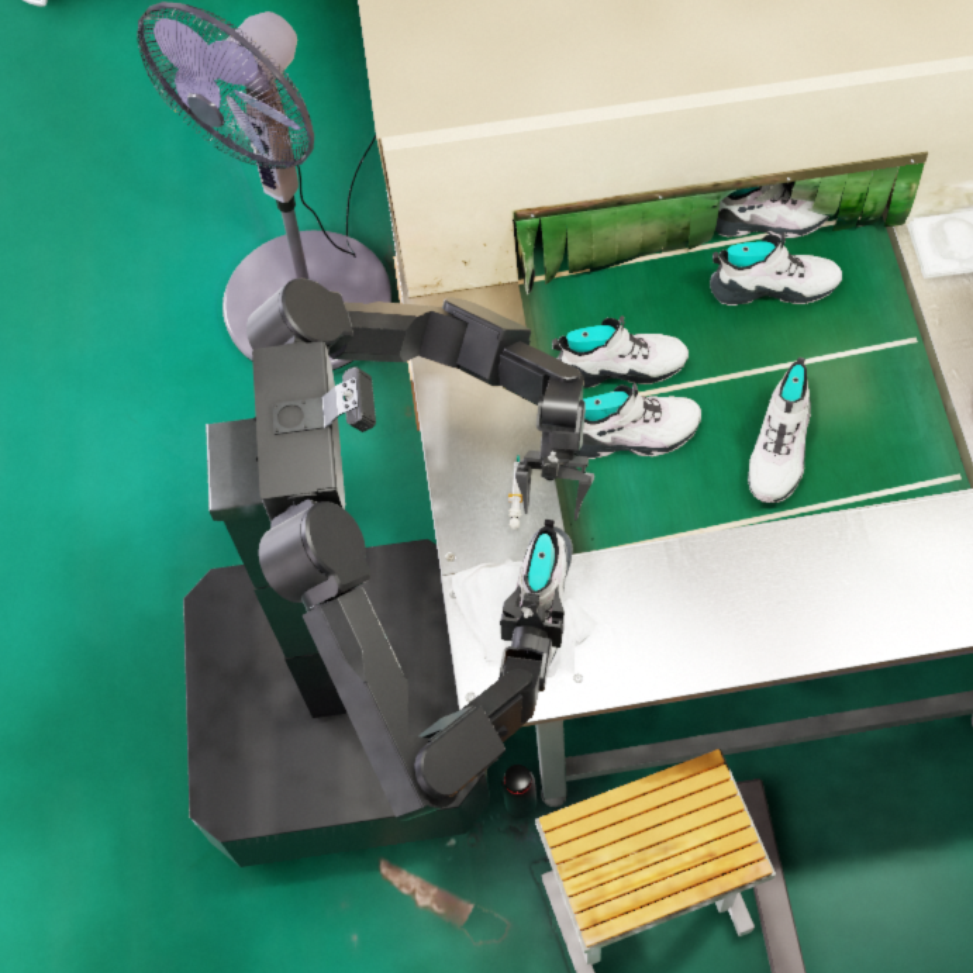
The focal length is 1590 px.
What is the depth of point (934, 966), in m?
3.290
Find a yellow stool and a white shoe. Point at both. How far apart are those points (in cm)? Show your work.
Yellow stool: at (683, 844), depth ≈ 291.7 cm
White shoe: at (785, 448), depth ≈ 296.8 cm
Offset across the image ≈ 75.1 cm
Depth offset = 296.8 - 291.7 = 5.1 cm
Total distance = √(offset across the image² + depth offset²) = √(75.1² + 5.1²) = 75.3 cm
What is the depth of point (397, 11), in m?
2.959
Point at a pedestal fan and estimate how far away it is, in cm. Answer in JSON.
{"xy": [248, 61], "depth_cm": 311.6}
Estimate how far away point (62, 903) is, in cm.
338.9
